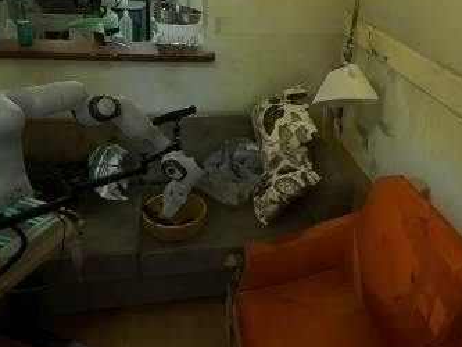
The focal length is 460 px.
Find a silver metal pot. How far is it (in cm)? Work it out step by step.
Pixel: (167, 13)
Edges: (154, 10), (199, 18)
Size in the image = √((199 - 154)² + (18 - 10)²) = 46 px
Physical size ≈ 23.3 cm
Depth = focal length · physical size / size in the image = 460 · 23.3 / 46 = 233.0 cm
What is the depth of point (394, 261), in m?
1.571
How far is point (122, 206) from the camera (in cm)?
225.0
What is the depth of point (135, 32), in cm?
352.4
